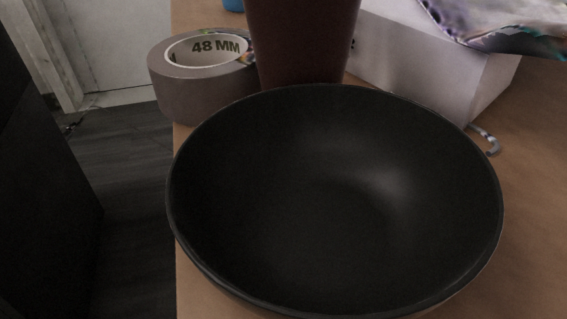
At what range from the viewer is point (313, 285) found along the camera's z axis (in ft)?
0.68

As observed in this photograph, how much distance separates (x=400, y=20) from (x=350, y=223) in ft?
0.60

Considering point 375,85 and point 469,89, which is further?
point 375,85

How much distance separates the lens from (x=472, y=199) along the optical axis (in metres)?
0.20

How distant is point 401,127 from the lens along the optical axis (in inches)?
9.86

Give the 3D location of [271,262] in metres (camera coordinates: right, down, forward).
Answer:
(-0.007, 0.061, 0.218)

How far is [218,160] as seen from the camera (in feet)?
0.80

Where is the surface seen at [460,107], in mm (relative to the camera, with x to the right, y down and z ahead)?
(141, -41, 301)

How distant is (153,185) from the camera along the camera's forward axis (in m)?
1.29

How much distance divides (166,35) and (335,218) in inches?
65.02

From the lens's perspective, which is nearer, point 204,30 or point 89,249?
point 204,30

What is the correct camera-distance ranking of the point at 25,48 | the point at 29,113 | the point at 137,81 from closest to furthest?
the point at 29,113 < the point at 25,48 < the point at 137,81

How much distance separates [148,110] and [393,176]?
158.0 centimetres

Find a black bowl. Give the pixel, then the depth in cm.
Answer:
(292,208), 25.0 cm

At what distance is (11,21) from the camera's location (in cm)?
138.0

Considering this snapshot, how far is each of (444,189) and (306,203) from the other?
87mm

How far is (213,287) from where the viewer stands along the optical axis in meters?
0.21

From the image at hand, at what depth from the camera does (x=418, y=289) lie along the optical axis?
188 millimetres
